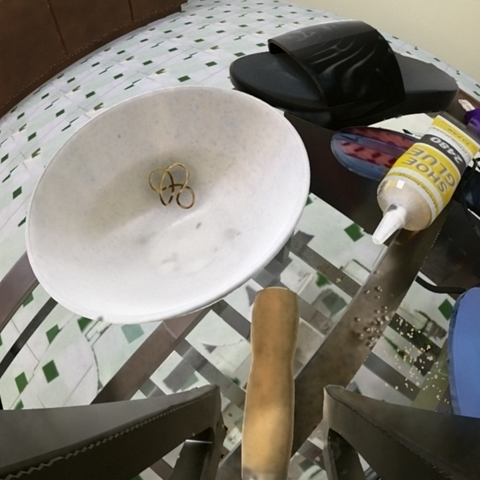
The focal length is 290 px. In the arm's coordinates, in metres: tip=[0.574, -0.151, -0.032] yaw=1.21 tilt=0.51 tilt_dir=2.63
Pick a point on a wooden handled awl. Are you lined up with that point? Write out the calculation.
Wooden handled awl: pixel (265, 423)
Where the gripper would land: (268, 402)
Offset right in the image ≈ -0.001 m
Offset up in the image ≈ -0.009 m
Image right, in the arm's axes = (cos(yaw), sin(yaw)) = (cos(1.21), sin(1.21)) = (0.353, 0.936)
Image up, in the arm's axes = (-sin(yaw), cos(yaw)) = (-0.936, 0.353)
Move = offset right · image right + offset up · image up = -0.001 · (0.353, 0.936) + (-0.009) · (-0.936, 0.353) = (0.008, -0.004) m
Target = tip + move = (0.574, -0.151) + (0.008, -0.004) = (0.582, -0.155) m
Distance to move = √(0.008² + (-0.004)²) = 0.009 m
Lined up (within 0.02 m)? 0.009 < 0.02, so yes
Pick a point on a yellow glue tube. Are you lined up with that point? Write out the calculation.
Yellow glue tube: pixel (429, 191)
Where the gripper would land: (268, 402)
Offset right in the image ≈ 0.083 m
Offset up in the image ≈ 0.098 m
Image right, in the arm's axes = (cos(yaw), sin(yaw)) = (cos(1.21), sin(1.21)) = (0.353, 0.936)
Image up, in the arm's axes = (-sin(yaw), cos(yaw)) = (-0.936, 0.353)
Move = offset right · image right + offset up · image up = 0.083 · (0.353, 0.936) + 0.098 · (-0.936, 0.353) = (-0.062, 0.112) m
Target = tip + move = (0.574, -0.151) + (-0.062, 0.112) = (0.512, -0.039) m
Distance to move = √((-0.062)² + 0.112²) = 0.128 m
Lined up (within 0.02 m)? 0.128 ≥ 0.02, so no
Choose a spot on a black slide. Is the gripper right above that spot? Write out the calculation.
Black slide: pixel (355, 77)
Where the gripper would land: (268, 402)
Offset right in the image ≈ 0.054 m
Offset up in the image ≈ 0.196 m
Image right, in the arm's axes = (cos(yaw), sin(yaw)) = (cos(1.21), sin(1.21)) = (0.353, 0.936)
Image up, in the arm's axes = (-sin(yaw), cos(yaw)) = (-0.936, 0.353)
Move = offset right · image right + offset up · image up = 0.054 · (0.353, 0.936) + 0.196 · (-0.936, 0.353) = (-0.164, 0.120) m
Target = tip + move = (0.574, -0.151) + (-0.164, 0.120) = (0.410, -0.031) m
Distance to move = √((-0.164)² + 0.120²) = 0.203 m
Lined up (within 0.02 m)? 0.203 ≥ 0.02, so no
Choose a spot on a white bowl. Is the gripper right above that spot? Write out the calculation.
White bowl: pixel (95, 260)
Where the gripper would land: (268, 402)
Offset right in the image ≈ -0.083 m
Offset up in the image ≈ 0.055 m
Image right, in the arm's axes = (cos(yaw), sin(yaw)) = (cos(1.21), sin(1.21)) = (0.353, 0.936)
Image up, in the arm's axes = (-sin(yaw), cos(yaw)) = (-0.936, 0.353)
Move = offset right · image right + offset up · image up = -0.083 · (0.353, 0.936) + 0.055 · (-0.936, 0.353) = (-0.081, -0.058) m
Target = tip + move = (0.574, -0.151) + (-0.081, -0.058) = (0.493, -0.209) m
Distance to move = √((-0.081)² + (-0.058)²) = 0.100 m
Lined up (within 0.02 m)? 0.100 ≥ 0.02, so no
